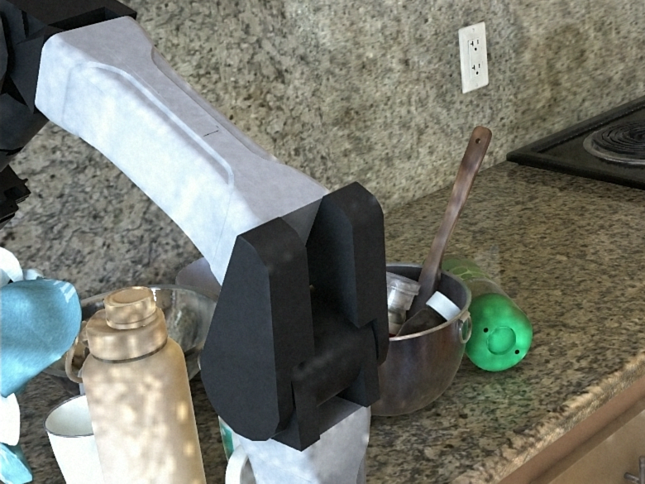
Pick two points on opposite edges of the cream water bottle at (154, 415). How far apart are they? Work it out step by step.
True size ≈ 9.0 cm
Opposite edges: (92, 426), (193, 409)
Size in the image = √((193 - 92)² + (426 - 409)²) = 102 px
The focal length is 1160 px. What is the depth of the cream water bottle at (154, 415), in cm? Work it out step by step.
Distance = focal length × true size / size in the image = 1160 × 9.0 / 102 = 102.4 cm
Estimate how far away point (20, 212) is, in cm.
142.2
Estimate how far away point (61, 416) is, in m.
1.17
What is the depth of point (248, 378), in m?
0.62
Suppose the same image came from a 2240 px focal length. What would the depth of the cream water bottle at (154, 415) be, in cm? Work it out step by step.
Distance = focal length × true size / size in the image = 2240 × 9.0 / 102 = 197.6 cm
